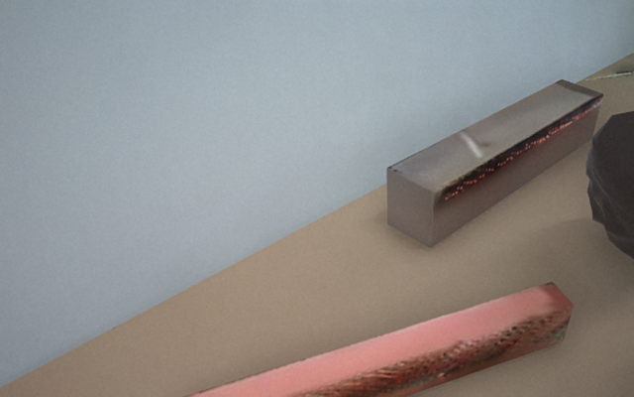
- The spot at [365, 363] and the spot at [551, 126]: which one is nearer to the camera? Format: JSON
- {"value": "spot at [365, 363]"}
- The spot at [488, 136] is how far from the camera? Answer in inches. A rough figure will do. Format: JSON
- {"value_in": 9}
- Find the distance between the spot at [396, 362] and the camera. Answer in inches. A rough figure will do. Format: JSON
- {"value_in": 6}
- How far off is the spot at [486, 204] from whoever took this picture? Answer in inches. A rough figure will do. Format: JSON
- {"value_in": 9}
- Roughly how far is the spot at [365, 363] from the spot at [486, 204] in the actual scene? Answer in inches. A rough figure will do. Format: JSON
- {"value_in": 4}
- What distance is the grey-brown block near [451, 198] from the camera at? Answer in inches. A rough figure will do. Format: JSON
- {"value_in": 8}
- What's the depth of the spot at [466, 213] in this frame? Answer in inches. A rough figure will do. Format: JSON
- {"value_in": 8}
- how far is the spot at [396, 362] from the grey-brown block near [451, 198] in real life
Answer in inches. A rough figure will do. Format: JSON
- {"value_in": 3}
